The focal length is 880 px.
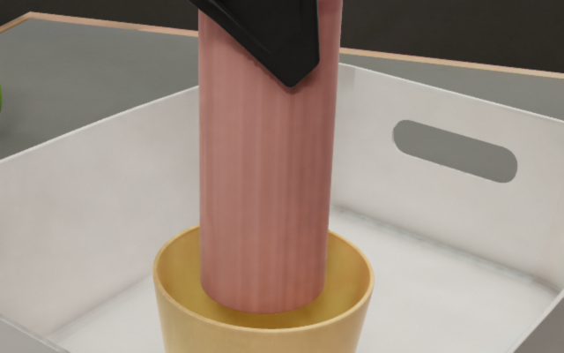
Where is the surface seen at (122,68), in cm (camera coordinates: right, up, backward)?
(-13.2, 9.0, -73.1)

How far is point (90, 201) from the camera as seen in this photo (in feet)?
1.297

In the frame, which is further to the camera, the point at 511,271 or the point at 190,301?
the point at 511,271

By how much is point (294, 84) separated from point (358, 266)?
91mm

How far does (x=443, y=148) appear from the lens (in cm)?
61.6

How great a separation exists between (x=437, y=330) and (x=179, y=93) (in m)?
0.168

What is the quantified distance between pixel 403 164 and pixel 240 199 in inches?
8.87

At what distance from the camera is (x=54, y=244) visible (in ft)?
1.249

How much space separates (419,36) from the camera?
97.7 cm

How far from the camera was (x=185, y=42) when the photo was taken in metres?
0.807

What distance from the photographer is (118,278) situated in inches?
16.44

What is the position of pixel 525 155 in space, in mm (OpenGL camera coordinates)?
(123, 10, -443)

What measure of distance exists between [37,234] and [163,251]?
0.086m

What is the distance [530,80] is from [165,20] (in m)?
0.447

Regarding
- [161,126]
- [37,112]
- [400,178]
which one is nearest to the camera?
[161,126]

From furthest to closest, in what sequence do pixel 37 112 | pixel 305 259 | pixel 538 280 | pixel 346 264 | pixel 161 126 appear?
1. pixel 37 112
2. pixel 538 280
3. pixel 161 126
4. pixel 346 264
5. pixel 305 259

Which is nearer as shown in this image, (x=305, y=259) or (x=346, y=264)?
(x=305, y=259)

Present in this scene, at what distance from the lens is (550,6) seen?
93.8cm

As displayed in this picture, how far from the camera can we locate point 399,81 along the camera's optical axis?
1.554 feet

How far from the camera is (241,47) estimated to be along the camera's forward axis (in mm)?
254

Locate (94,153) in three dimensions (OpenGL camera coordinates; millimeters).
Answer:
(-84, 10, -393)

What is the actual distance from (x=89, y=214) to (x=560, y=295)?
0.210 m

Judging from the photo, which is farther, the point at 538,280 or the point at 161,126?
the point at 538,280
